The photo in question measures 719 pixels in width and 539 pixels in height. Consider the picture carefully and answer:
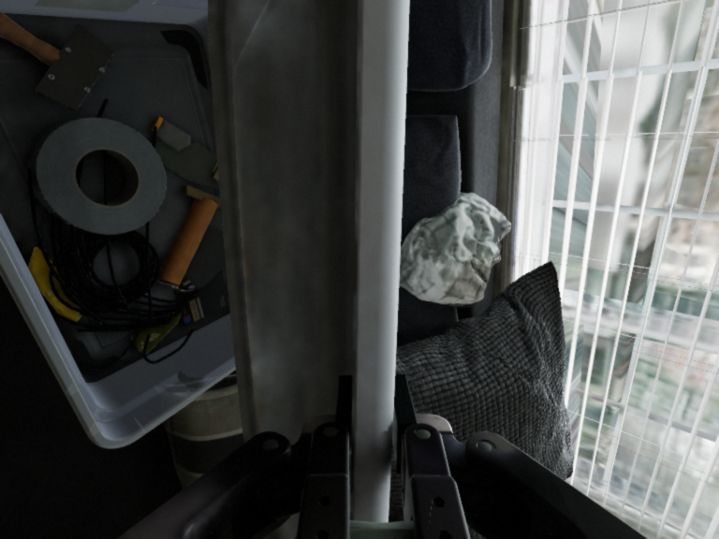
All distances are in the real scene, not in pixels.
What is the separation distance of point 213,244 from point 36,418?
366 mm

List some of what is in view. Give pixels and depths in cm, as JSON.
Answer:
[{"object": "wooden handle", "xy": [185, 253], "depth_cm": 65.0}]

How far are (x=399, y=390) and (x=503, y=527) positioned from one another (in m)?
0.055

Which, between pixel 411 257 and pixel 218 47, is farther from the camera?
pixel 411 257

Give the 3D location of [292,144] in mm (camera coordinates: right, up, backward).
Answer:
(-36, 66, -203)

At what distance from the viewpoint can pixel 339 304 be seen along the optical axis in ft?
0.593

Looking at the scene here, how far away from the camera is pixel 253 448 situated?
115 millimetres

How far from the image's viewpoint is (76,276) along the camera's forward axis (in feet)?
1.840

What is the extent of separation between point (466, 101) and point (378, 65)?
661mm

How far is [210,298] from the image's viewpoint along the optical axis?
2.393 feet

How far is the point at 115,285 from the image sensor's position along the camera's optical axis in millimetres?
571

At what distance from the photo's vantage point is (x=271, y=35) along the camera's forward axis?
0.230 m

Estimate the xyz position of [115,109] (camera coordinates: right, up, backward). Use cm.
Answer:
(-35.5, 23.4, -55.8)

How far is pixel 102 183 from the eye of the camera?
0.563 meters

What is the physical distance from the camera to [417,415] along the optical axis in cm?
13.9

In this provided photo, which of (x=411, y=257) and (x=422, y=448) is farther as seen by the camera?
(x=411, y=257)

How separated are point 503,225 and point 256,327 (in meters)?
0.575

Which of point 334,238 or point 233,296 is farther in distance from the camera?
point 233,296
